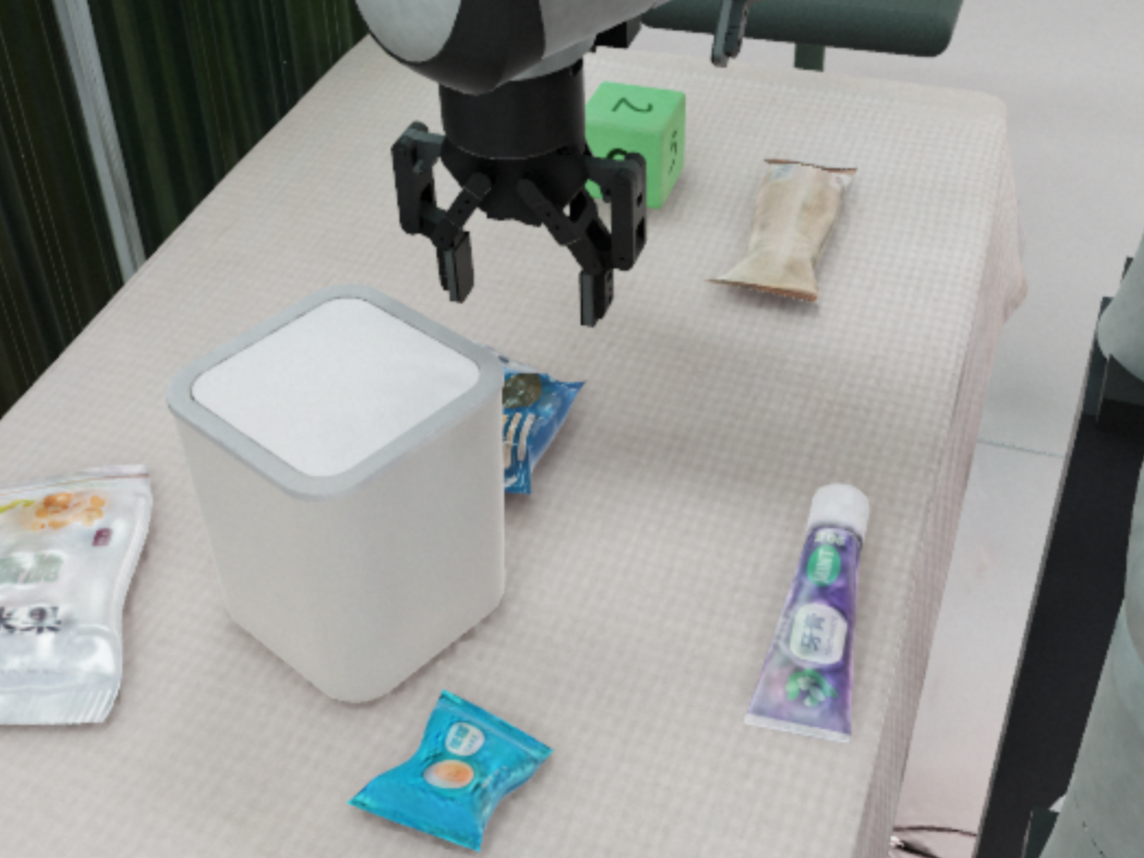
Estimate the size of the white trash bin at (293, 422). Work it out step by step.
True size ~ 21.4 cm
Edges: (309, 295), (416, 668)
Size in the image = sqrt((416 - 309)**2 + (668 - 295)**2) = 388 px
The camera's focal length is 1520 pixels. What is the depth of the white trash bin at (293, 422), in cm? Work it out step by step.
Depth = focal length * true size / size in the image = 1520 * 21.4 / 388 = 83.8 cm
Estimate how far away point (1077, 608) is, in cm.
108.9
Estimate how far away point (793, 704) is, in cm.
80.7
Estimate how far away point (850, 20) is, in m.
2.053
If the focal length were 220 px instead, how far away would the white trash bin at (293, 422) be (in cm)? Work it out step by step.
Depth = focal length * true size / size in the image = 220 * 21.4 / 388 = 12.1 cm
